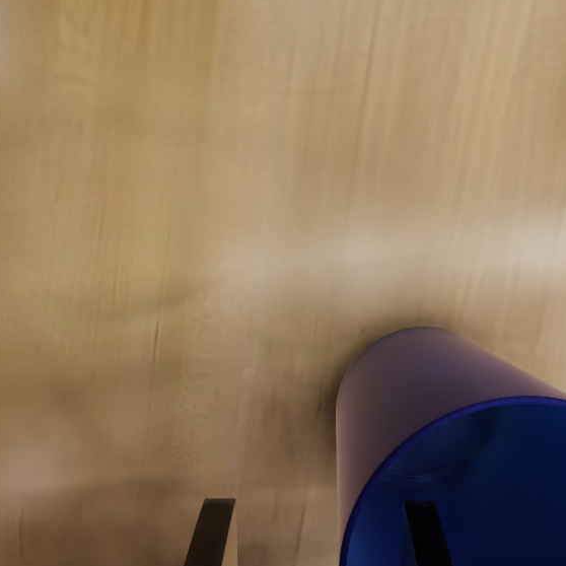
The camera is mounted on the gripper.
Measured from the camera, the closer of the surface at (413, 413) and the surface at (429, 354) is the surface at (413, 413).
The scene depth at the surface at (345, 157) is 8.6 in.
The surface at (101, 316) appears at a camera distance of 8.9 in.
The camera sees the surface at (403, 99) at a depth of 8.4 in.
The surface at (490, 157) has a depth from the camera of 8.6 in.
